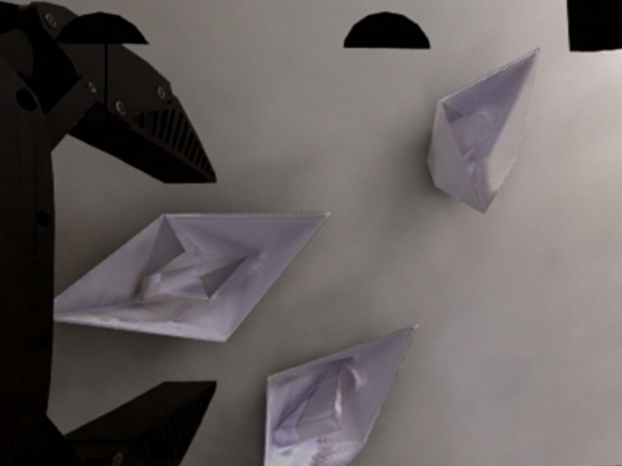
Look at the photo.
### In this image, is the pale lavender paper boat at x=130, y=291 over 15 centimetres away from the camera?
yes

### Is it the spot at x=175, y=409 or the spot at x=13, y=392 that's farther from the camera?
Depth comparison of the spot at x=175, y=409 and the spot at x=13, y=392: the farther is the spot at x=175, y=409.

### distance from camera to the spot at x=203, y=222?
Along the camera's viewing axis, the spot at x=203, y=222 is 24.8 centimetres out.

